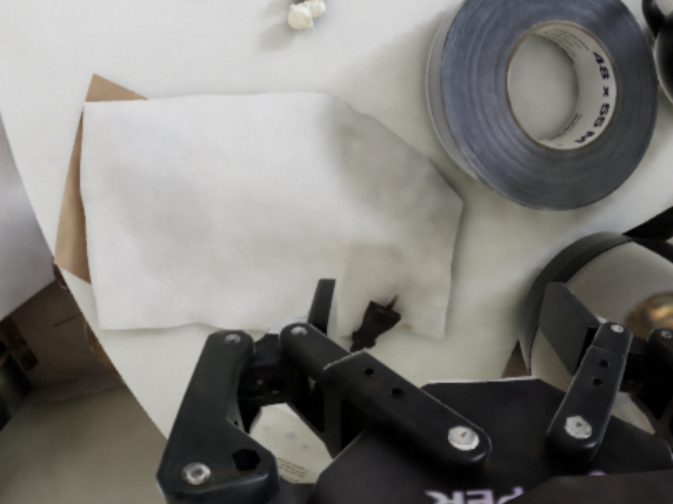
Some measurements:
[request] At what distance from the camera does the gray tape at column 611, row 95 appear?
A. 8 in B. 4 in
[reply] A
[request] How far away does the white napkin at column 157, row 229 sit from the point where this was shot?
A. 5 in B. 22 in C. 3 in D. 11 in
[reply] D
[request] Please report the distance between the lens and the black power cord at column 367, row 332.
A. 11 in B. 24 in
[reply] A
